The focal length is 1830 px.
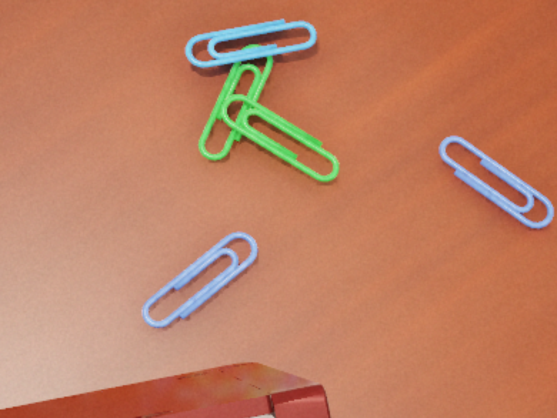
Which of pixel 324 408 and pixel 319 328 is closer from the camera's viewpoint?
pixel 324 408

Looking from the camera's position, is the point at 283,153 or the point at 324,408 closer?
the point at 324,408

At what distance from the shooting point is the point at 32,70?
1.258ft

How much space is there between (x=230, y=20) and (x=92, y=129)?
3.8cm

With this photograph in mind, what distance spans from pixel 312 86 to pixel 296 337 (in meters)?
0.06

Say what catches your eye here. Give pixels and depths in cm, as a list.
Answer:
- blue paper clip (472, 181): 37.9 cm
- green paper clip (232, 79): 38.3 cm

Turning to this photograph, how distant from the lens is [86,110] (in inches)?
15.02

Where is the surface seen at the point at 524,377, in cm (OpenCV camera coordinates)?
(5.0, 3.4, 36.9)

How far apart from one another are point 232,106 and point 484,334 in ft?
0.23

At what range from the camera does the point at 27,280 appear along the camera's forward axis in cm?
36.9

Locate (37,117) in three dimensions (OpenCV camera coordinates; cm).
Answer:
(-5.0, -1.9, 38.0)

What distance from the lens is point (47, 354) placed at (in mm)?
364

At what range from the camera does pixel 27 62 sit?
1.260 feet

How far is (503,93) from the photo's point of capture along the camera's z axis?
389 millimetres

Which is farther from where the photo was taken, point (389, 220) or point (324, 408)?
point (389, 220)

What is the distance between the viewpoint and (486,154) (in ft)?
1.26

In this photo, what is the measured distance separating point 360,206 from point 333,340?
0.097 ft

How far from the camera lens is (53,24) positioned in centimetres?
38.7
